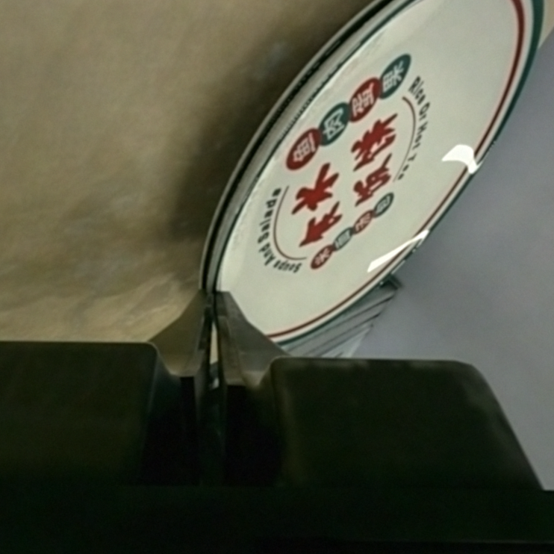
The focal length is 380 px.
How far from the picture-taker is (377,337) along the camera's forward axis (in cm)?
52.9

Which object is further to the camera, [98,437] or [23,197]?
[23,197]

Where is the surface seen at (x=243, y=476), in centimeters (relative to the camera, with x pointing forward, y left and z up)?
(7.6, 0.8, -3.5)

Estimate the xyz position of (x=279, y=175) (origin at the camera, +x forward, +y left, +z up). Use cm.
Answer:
(15.1, 0.1, 4.3)

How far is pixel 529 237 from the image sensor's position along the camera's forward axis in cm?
38.4

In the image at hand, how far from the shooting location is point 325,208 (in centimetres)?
19.8

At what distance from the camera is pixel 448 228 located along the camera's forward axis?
16.86 inches

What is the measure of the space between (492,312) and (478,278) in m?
0.034

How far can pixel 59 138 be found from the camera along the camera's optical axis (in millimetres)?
93

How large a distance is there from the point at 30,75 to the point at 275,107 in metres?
0.066

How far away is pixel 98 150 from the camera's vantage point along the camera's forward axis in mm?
103

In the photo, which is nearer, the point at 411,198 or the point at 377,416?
the point at 377,416

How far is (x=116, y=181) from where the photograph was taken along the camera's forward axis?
0.379 feet

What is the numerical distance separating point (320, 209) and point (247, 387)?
146mm

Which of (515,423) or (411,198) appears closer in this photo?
(411,198)

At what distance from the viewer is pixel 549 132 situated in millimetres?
349
